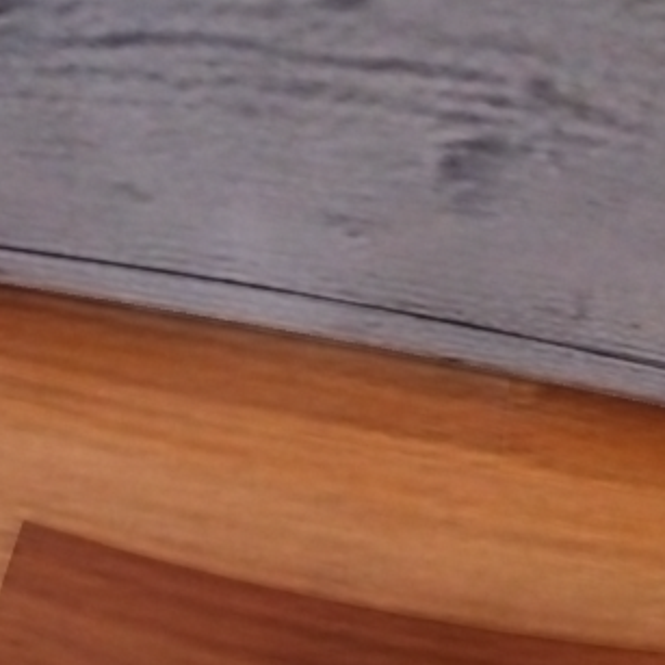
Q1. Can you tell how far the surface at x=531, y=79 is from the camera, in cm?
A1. Looks like 8.0 cm.

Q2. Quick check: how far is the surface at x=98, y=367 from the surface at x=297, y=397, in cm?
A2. ~4.2 cm

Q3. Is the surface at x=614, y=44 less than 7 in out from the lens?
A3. yes

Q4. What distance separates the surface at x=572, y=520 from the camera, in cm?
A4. The camera is 12.3 cm from the surface at x=572, y=520.

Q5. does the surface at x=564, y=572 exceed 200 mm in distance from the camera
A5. no

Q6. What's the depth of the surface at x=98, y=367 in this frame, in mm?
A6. 141 mm or so.

